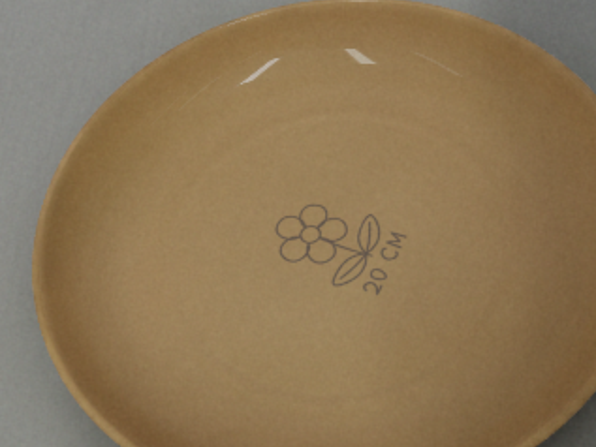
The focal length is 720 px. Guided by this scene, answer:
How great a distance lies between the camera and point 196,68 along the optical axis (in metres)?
0.30

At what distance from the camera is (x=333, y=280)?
25.0 centimetres

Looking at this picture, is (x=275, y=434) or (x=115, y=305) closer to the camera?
(x=275, y=434)

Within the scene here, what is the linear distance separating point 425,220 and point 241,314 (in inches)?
2.91

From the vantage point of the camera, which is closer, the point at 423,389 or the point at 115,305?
the point at 423,389

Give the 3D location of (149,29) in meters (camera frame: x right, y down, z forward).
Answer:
(-0.069, -0.090, 0.347)

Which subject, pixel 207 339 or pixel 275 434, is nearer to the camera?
pixel 275 434

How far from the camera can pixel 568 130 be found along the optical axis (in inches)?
10.20

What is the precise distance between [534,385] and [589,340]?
0.02m

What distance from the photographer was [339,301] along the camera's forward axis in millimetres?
245

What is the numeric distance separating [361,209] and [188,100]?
86mm

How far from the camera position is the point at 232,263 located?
10.21 inches

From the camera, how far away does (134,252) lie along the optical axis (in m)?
0.27

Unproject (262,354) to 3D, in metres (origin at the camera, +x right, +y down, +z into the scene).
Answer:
(-0.012, 0.044, 0.237)

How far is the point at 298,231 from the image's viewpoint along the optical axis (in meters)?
0.26

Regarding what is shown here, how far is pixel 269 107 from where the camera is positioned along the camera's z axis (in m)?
0.30

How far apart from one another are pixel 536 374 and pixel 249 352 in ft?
0.30

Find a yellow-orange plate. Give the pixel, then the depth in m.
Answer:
(433, 265), 0.248 m
